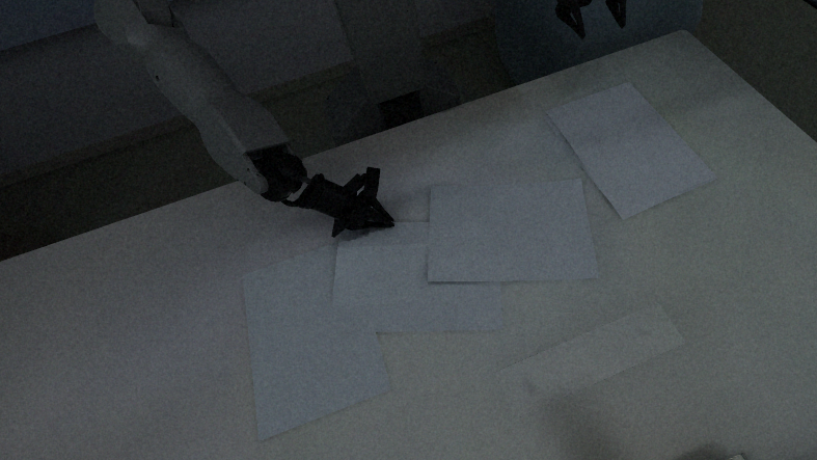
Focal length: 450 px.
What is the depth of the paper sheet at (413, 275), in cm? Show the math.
Real size ≈ 20.5 cm
Edge pixels: (413, 222), (415, 331)
Size in the image = √((415 − 413)² + (331 − 222)²) = 109 px
Distance = focal length × real size ÷ size in the image = 450 × 20.5 ÷ 109 = 84.6 cm
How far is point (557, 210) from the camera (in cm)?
85.9
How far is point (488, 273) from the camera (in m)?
0.796
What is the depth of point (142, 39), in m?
0.773
